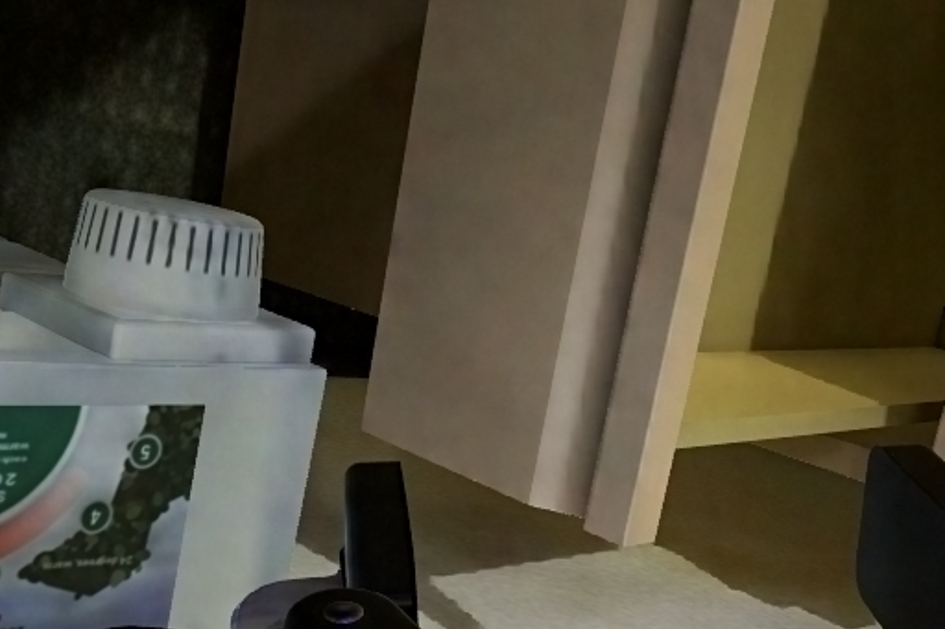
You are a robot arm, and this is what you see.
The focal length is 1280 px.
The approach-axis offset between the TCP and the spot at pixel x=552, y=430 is 30.2 cm.
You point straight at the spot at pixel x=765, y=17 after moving 10.1 cm to the right and 4.1 cm up.
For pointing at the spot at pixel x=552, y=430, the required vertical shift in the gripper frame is down.
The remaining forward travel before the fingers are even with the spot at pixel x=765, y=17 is 29.7 cm.
